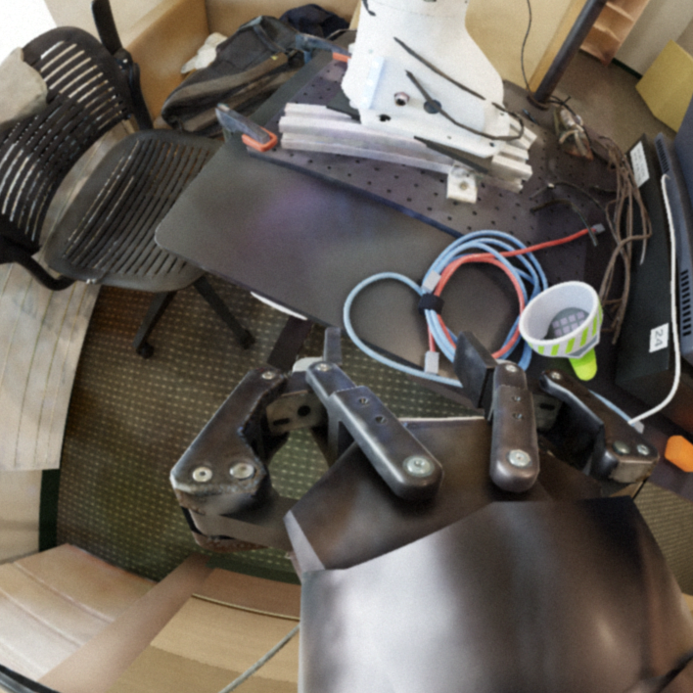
**Estimate the distance between the camera and the handheld gadget near x=566, y=317. [millimetres] Just the number.**
330

**Tell me the distance from the viewpoint to the black chair near x=124, y=222. [millimetres] Just the number.**
673

**How far back from the lens is the spot at pixel x=315, y=236? [millimetres] Just the number.**
366

**Depth of the spot at pixel x=154, y=143 from the viewer? [millimetres] Just the number.**
703

**Which is the more distant of the spot at pixel x=306, y=252 and the spot at pixel x=91, y=520?**
spot at pixel x=91, y=520

**How far are the handheld gadget near x=566, y=317 and the black chair near x=124, y=222 from each other? [millimetres] Just the number.**
872

